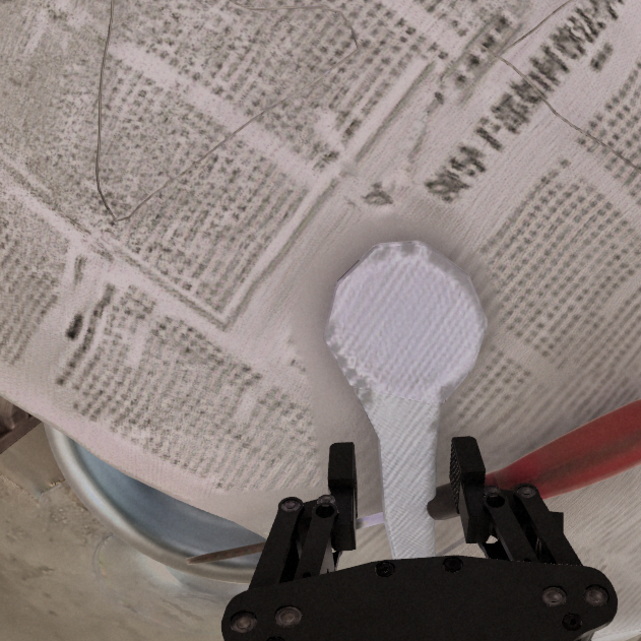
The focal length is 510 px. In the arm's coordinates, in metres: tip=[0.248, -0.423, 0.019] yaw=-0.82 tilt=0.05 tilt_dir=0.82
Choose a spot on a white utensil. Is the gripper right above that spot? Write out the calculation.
White utensil: pixel (379, 333)
Spot straight below the gripper: (402, 455)
Error right in the picture ≈ -0.006 m
Error up in the picture ≈ 0.043 m
Picture right, in the arm's axes = (cos(yaw), sin(yaw)) = (cos(-0.82), sin(-0.82)) = (0.682, -0.731)
Picture up, in the arm's axes = (-sin(yaw), cos(yaw)) = (0.731, 0.682)
Move = error right × picture right + error up × picture up = -0.006 × (0.682, -0.731) + 0.043 × (0.731, 0.682) = (0.027, 0.034) m
Goal = tip + move = (0.248, -0.423) + (0.027, 0.034) = (0.275, -0.389) m
Distance to move = √(0.027² + 0.034²) = 0.043 m
Lined up (within 0.02 m)? 0.043 ≥ 0.02, so no
